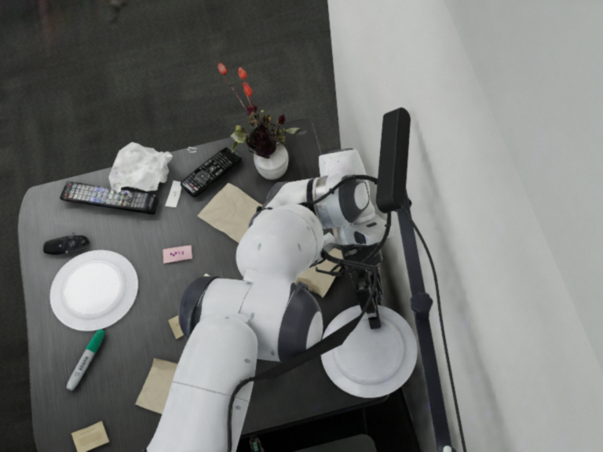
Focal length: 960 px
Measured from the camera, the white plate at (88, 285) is 2.0 metres away.
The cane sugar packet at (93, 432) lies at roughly 1.8 metres from the camera.
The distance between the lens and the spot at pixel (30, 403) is 2.8 metres.
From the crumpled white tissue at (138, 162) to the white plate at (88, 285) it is 0.3 metres.
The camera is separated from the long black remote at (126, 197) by 2.1 metres.
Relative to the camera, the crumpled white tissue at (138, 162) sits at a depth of 2.1 metres.
